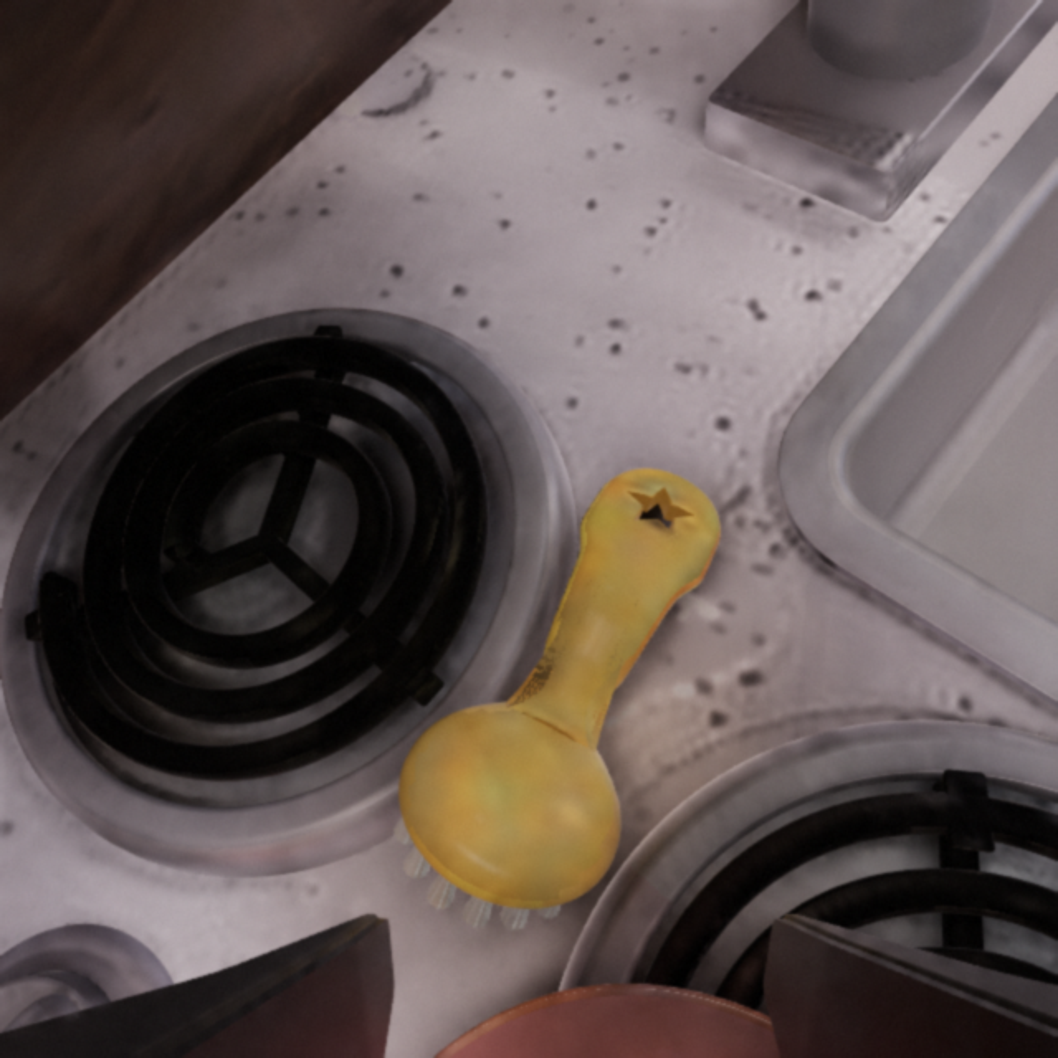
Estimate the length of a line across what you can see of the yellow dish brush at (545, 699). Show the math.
Actual span ≈ 8.9 cm
Opposite edges: (471, 924), (620, 474)
Span in pixels = √((620 − 471)² + (924 − 474)²) = 474 px
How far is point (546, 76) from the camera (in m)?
0.263
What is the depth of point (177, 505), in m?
0.199
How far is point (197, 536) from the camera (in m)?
0.200
